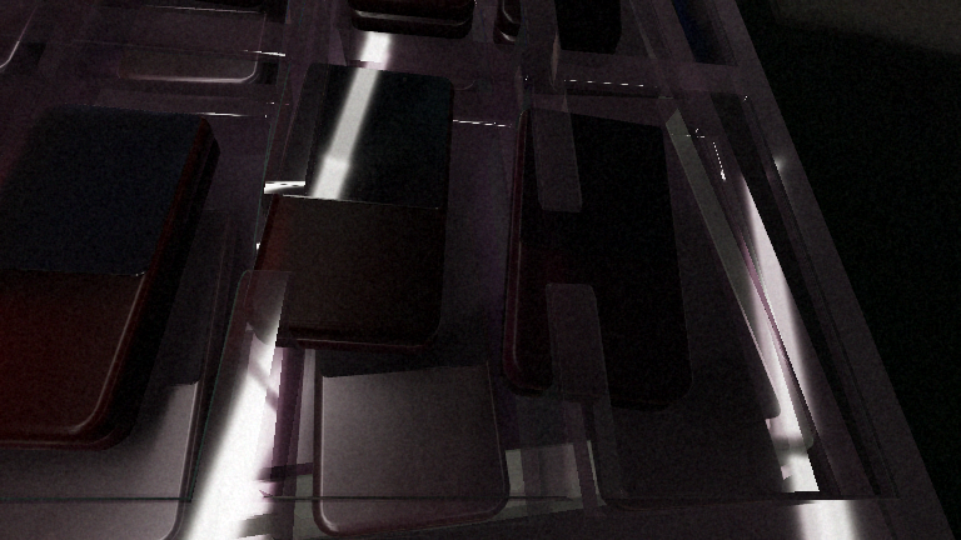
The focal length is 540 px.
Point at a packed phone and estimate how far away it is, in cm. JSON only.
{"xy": [631, 268], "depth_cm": 16.3}
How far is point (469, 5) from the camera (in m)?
0.219
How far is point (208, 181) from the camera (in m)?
0.174
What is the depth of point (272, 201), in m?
0.160
